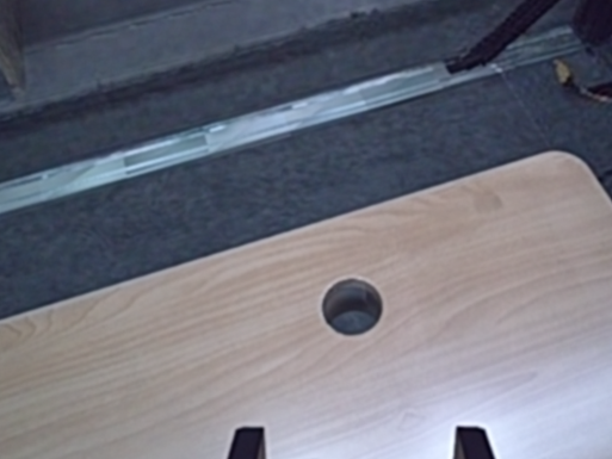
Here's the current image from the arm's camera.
[request] what is distance of point (122,353) to the camera
A rough figure will do.
[reply] 0.49 m
[request] what is distance of point (581,305) to the camera
A rough figure will do.
[reply] 0.47 m
[request] what is distance of point (240,295) to the camera
A rough figure will do.
[reply] 0.50 m
[request] what is distance of point (368,241) to the camera
A rough figure will do.
[reply] 0.51 m
[request] what is distance of point (519,262) to the camera
A rough figure will do.
[reply] 0.49 m
